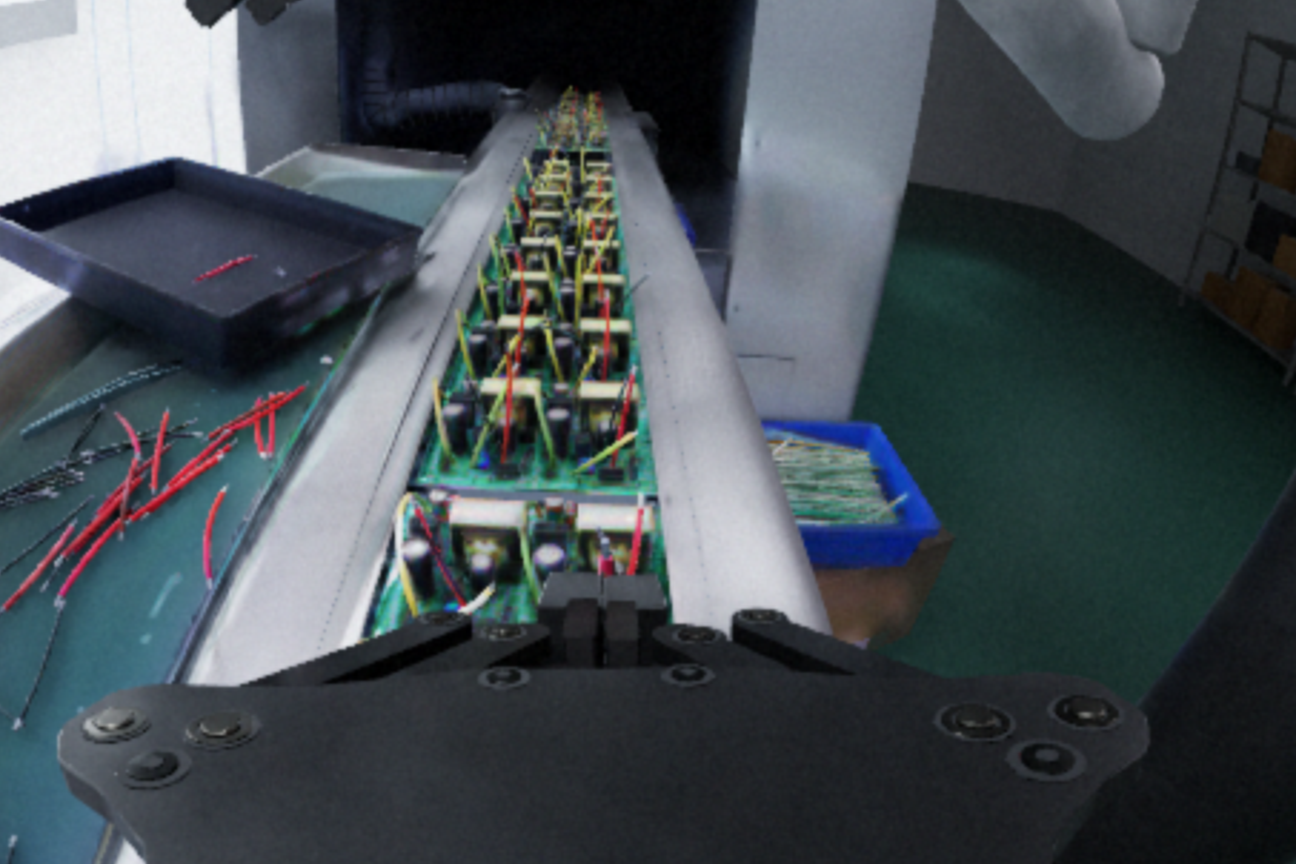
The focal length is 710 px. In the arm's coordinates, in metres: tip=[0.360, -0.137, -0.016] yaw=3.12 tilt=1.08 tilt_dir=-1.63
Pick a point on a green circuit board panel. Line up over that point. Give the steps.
Green circuit board panel: at (562, 359)
Spot straight below the gripper: (587, 801)
Error right in the picture ≈ -0.017 m
Error up in the picture ≈ 0.217 m
Picture right, in the arm's axes = (cos(yaw), sin(yaw)) = (cos(3.12), sin(3.12)) = (-1.000, 0.022)
Picture up, in the arm's axes = (-sin(yaw), cos(yaw)) = (-0.022, -1.000)
Move = error right * picture right + error up * picture up = -0.017 * (-1.000, 0.022) + 0.217 * (-0.022, -1.000) = (0.012, -0.217) m
New position = tip + move = (0.360, -0.137) + (0.012, -0.217) = (0.372, -0.354) m
Distance to move = sqrt(0.012^2 + (-0.217)^2) = 0.217 m
Lined up before the move (within 0.02 m)? 0.217 >= 0.02, so no
